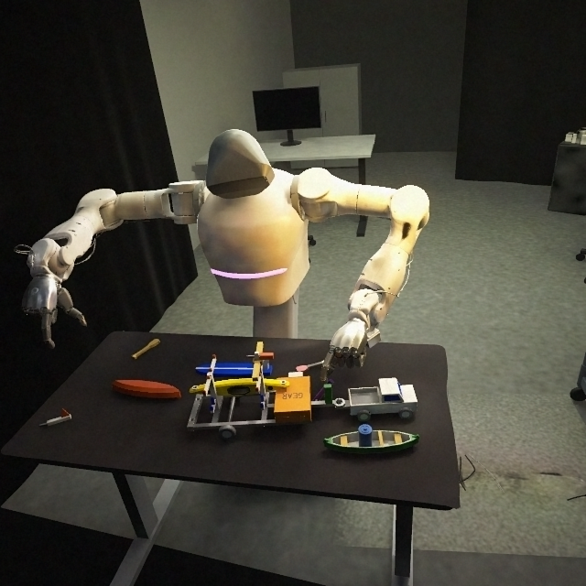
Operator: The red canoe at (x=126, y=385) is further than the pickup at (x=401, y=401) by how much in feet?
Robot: approximately 0.6 ft
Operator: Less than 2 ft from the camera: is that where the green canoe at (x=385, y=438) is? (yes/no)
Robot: no
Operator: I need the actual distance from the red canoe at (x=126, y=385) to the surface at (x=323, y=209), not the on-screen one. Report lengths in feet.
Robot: approximately 2.6 ft
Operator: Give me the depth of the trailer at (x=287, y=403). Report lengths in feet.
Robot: approximately 4.1 ft
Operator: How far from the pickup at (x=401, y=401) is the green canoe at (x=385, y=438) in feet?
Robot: approximately 0.3 ft
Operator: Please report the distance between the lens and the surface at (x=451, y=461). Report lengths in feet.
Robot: approximately 3.7 ft
